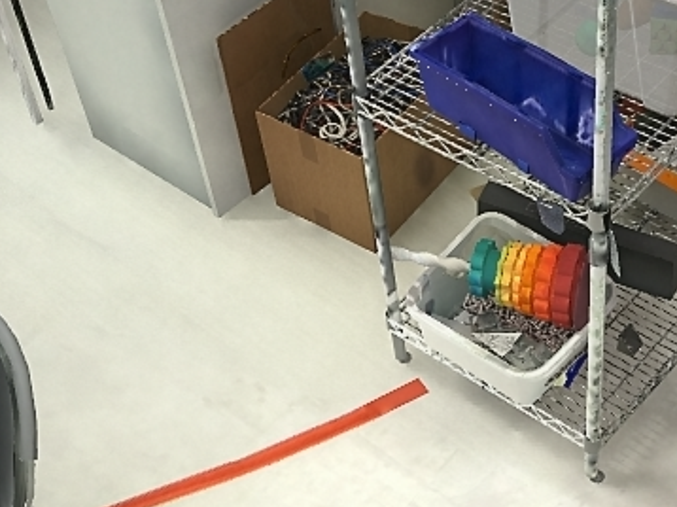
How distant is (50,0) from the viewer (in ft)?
10.032

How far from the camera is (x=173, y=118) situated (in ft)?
9.733

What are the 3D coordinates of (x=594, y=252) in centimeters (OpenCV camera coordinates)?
(40.4, -0.1, 199.1)

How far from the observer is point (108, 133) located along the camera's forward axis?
3282mm

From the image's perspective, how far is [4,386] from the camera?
5.663 ft

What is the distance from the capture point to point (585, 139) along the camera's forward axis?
2.020 meters

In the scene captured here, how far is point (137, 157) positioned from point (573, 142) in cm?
149.8

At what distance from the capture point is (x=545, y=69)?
6.630 feet

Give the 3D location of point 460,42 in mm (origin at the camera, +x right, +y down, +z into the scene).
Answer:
(204, -351, 2124)

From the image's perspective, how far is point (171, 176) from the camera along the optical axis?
317.0 cm

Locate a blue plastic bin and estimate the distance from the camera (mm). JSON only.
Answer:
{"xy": [458, 65], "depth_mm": 2152}

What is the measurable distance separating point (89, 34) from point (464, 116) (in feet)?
4.154

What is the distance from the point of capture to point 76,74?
320.5cm
